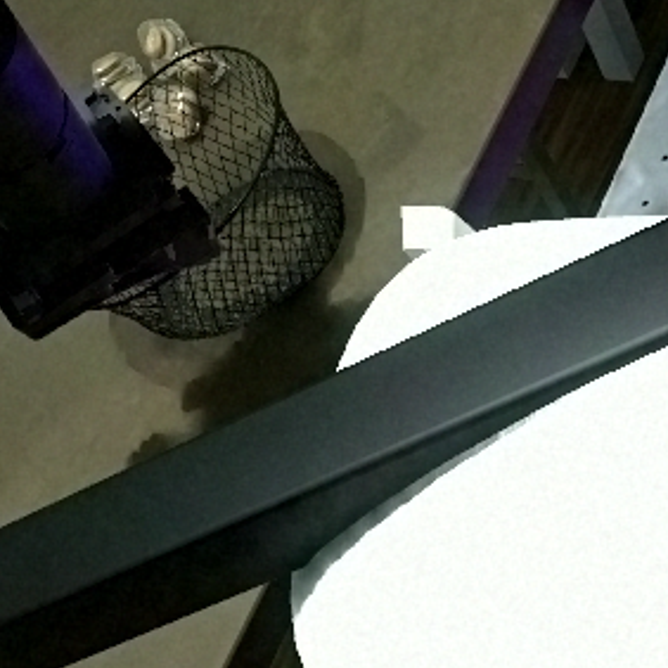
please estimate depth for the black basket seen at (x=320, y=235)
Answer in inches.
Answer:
28.1
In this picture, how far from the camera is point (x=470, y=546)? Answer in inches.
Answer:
4.6
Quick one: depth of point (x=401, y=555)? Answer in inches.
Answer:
4.9
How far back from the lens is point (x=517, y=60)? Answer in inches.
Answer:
27.7
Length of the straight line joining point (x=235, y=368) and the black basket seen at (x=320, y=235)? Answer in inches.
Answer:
4.2
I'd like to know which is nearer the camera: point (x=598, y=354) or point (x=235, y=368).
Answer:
point (x=598, y=354)
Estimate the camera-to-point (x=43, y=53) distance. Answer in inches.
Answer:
39.8
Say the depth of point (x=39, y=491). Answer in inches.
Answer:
29.0
